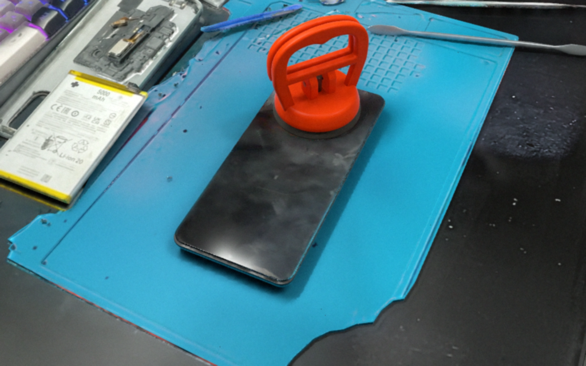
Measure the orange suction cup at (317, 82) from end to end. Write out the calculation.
Real size: about 7.6 cm
Opposite edges: (317, 18), (317, 139)
Size in the image = 139 - 18 = 121 px
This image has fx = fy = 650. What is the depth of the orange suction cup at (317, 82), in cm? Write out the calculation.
Distance = focal length * real size / size in the image = 650 * 7.6 / 121 = 40.8 cm
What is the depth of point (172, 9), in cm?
50.3
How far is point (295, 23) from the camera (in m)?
0.52
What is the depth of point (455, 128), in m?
0.44
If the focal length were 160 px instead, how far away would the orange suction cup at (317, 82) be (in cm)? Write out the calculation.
Distance = focal length * real size / size in the image = 160 * 7.6 / 121 = 10.0 cm
